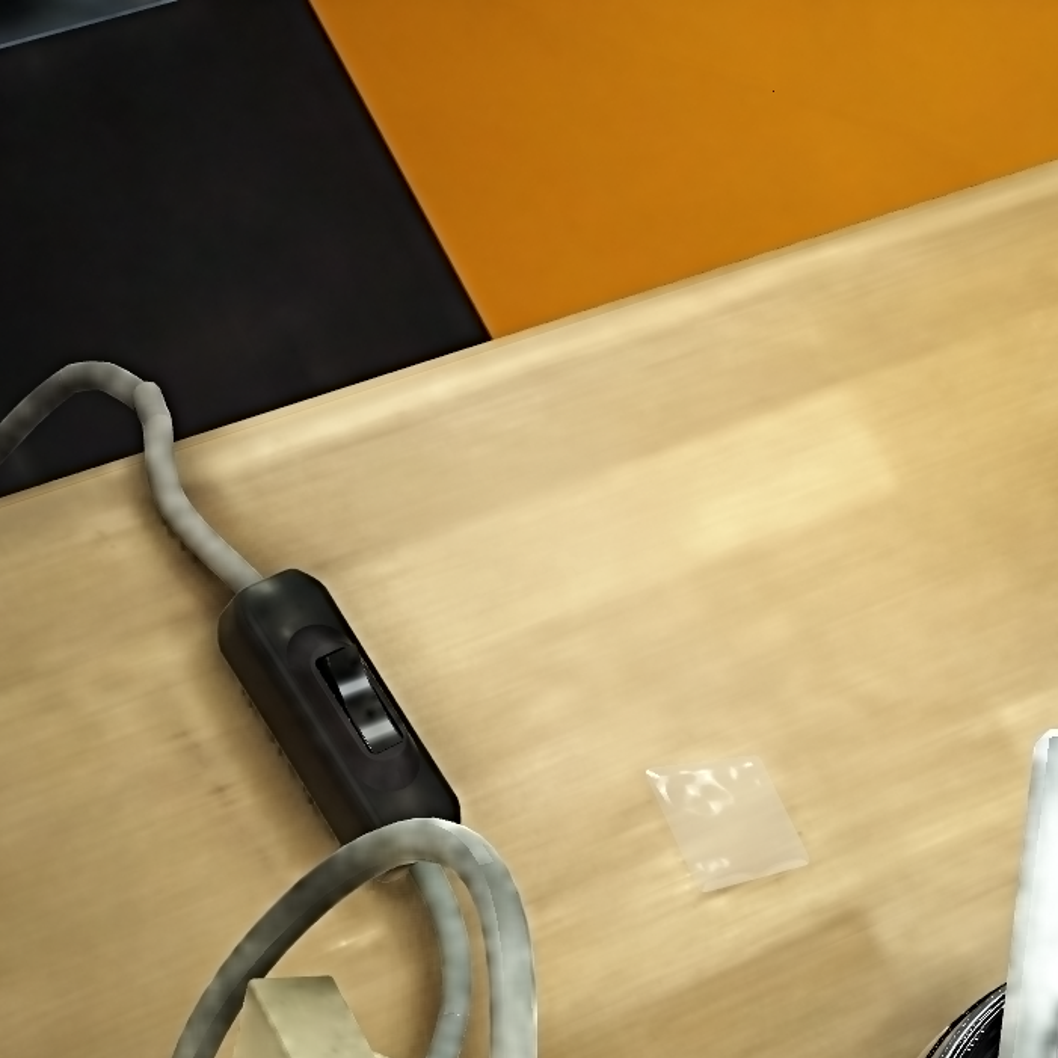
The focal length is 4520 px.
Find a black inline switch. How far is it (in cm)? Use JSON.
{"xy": [361, 762], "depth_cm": 88.0}
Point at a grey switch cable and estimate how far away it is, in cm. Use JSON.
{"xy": [157, 467], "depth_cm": 90.1}
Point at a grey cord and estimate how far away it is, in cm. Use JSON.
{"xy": [444, 919], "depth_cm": 88.4}
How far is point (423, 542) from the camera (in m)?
0.932
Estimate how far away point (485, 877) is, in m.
0.581
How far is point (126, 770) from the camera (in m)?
0.878
